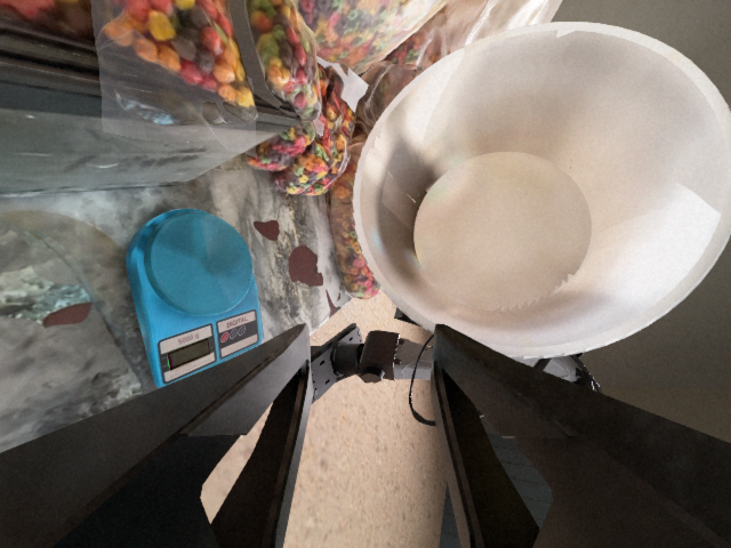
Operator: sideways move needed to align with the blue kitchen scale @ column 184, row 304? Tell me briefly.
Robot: Something like 208 mm left.
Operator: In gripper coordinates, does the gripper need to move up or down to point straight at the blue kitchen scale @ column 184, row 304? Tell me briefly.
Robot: It's down.
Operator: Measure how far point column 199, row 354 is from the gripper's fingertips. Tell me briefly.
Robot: Around 343 mm to point column 199, row 354.
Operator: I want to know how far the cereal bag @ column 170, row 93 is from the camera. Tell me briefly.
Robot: 166 mm.
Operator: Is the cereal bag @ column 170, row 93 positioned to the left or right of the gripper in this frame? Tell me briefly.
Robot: Should be left.
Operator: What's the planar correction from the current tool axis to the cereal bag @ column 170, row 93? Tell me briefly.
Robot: You'd move 115 mm left and 88 mm up.
